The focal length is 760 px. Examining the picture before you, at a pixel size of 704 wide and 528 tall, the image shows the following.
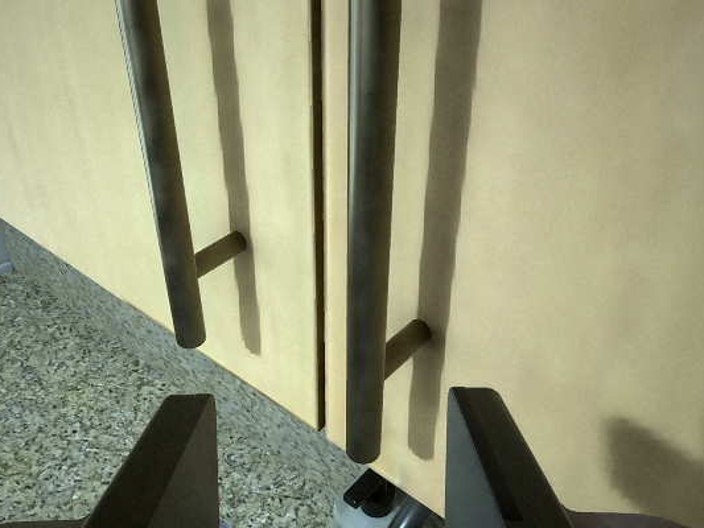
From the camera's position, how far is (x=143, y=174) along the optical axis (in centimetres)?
32.6

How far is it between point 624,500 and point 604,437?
2.3cm

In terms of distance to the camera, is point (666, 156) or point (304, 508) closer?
point (666, 156)

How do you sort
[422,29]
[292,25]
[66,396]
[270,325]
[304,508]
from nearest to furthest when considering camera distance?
1. [422,29]
2. [292,25]
3. [270,325]
4. [304,508]
5. [66,396]

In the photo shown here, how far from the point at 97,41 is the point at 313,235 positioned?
12.3 centimetres

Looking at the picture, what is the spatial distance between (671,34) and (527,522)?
0.424 feet

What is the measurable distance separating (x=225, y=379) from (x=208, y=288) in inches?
28.79

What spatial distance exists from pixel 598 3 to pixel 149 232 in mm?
238

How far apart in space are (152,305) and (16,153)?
0.115 meters

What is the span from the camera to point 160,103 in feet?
0.775

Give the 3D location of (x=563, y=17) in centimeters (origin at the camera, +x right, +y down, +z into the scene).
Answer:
(4.8, -5.6, 17.2)

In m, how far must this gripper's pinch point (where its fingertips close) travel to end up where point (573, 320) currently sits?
0.129

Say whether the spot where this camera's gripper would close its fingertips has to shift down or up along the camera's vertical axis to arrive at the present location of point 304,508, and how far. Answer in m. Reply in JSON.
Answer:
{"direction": "down", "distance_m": 0.294}

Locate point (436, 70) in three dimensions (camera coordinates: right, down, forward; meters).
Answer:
(0.022, -0.051, 0.201)

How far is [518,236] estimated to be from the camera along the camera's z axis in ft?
0.686

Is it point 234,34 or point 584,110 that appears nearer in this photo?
point 584,110

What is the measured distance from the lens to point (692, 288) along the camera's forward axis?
0.182 metres

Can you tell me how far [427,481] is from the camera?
294mm

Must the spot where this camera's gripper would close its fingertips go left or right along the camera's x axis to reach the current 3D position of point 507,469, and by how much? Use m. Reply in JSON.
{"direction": "right", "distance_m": 0.017}

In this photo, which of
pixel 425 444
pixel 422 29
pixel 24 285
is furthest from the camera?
pixel 24 285

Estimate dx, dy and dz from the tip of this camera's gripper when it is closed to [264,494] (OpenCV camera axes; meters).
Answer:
(-0.113, 0.281, 0.905)

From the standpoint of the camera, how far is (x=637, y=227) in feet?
0.604

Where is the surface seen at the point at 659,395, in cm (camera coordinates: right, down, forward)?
(8.2, 3.5, 20.3)

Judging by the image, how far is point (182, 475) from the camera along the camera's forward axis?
7.6cm

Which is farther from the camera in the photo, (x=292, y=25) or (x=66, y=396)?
(x=66, y=396)

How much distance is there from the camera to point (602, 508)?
9.34 inches

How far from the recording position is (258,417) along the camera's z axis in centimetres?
103.2
